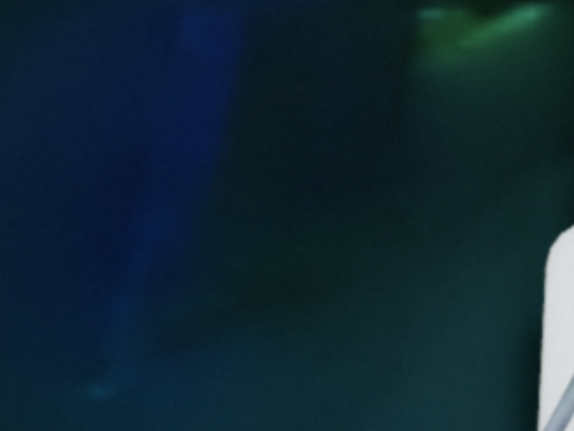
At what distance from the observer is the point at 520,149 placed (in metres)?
0.50

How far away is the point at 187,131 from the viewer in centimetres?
53.0

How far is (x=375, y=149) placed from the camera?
510mm

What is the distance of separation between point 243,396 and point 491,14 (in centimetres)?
13.1

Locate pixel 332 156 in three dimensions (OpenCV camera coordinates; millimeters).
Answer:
(13, -17, 513)

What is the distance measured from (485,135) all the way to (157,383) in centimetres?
11.4

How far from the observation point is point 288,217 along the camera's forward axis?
0.51 metres

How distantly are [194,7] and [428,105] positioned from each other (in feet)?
0.27

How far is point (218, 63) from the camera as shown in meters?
0.54

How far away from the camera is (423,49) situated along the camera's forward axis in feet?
1.70

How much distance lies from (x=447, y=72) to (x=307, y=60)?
0.04 m

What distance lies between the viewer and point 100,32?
0.55 metres

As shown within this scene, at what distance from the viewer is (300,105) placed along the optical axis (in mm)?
523

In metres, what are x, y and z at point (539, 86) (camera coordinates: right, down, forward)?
(0.071, -0.036, 0.503)

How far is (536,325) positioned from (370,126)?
0.260ft

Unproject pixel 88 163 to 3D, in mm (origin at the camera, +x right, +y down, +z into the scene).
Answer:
(-58, -15, 536)

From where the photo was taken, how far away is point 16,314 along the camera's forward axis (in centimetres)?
52.1
